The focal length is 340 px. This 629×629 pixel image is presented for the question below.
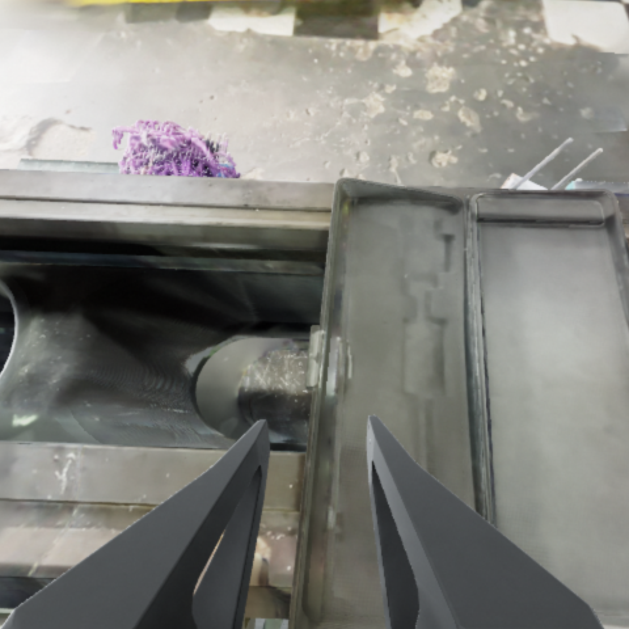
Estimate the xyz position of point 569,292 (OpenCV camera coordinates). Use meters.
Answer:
(0.195, -0.016, 0.249)

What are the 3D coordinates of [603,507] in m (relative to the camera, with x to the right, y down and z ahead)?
(0.180, 0.120, 0.196)

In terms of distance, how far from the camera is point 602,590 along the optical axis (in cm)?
18.1

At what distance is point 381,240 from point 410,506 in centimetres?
23.3

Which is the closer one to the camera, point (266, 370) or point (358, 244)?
point (358, 244)

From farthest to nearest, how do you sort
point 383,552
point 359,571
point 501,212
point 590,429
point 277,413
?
point 277,413 > point 501,212 > point 590,429 > point 359,571 > point 383,552

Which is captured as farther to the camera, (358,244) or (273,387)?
(273,387)

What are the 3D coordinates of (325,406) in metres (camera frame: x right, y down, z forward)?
(0.008, 0.063, 0.226)

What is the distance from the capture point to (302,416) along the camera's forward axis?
68.8 cm

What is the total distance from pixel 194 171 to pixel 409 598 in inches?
29.49

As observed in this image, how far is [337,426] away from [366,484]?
0.039m

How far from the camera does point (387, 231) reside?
0.275 m

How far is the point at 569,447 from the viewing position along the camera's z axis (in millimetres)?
210

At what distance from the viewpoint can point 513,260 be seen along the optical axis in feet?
0.855

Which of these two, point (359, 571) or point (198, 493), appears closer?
point (198, 493)

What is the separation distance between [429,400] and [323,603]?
13.5 cm

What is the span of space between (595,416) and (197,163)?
0.733 metres

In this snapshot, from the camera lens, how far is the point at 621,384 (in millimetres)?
223

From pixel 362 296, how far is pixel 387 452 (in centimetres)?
17.8

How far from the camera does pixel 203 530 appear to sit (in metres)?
0.064

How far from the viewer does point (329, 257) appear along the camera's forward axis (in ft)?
0.802

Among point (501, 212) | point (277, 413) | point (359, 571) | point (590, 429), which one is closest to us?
point (359, 571)

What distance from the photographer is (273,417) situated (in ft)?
2.263
